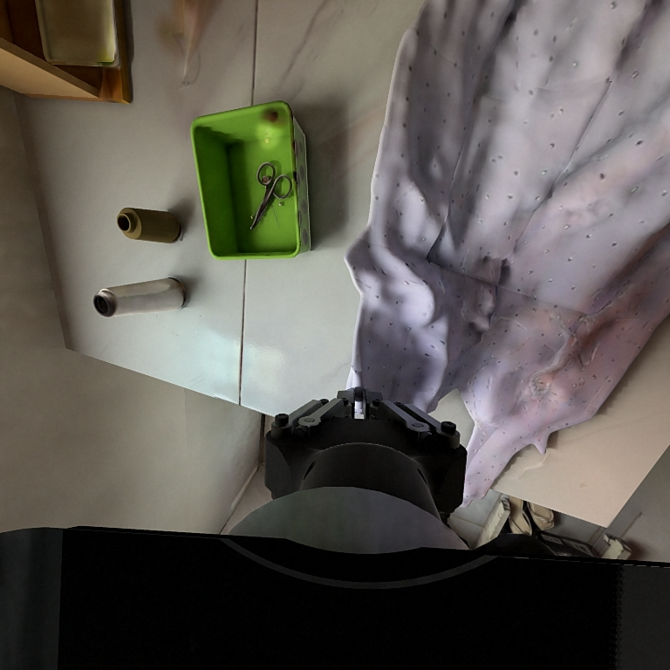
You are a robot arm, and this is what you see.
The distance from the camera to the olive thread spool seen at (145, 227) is 13.2 inches.
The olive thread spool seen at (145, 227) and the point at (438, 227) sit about 14.0 inches from each other.
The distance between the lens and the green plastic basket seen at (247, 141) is 12.7 inches.
